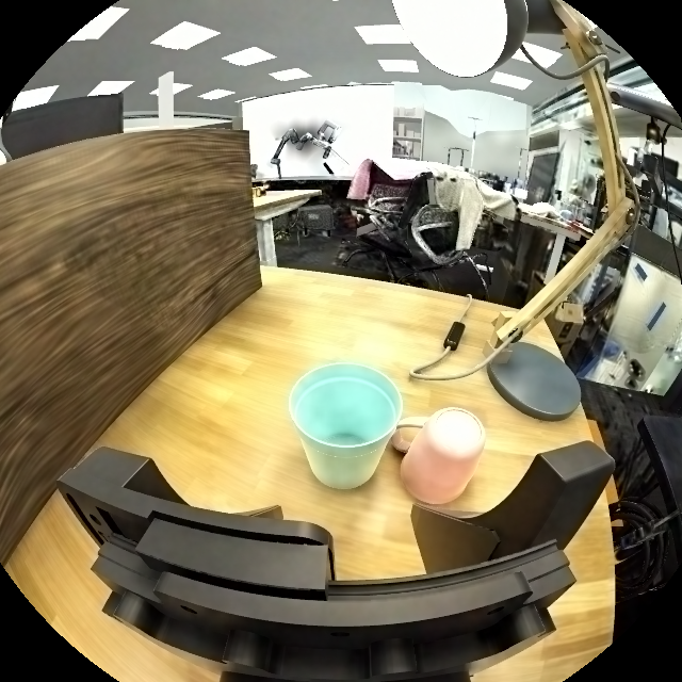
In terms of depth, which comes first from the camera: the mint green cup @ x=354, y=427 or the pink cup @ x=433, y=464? The pink cup.
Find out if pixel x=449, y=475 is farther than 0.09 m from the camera Yes.
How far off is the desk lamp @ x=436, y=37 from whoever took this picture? 0.142 m.
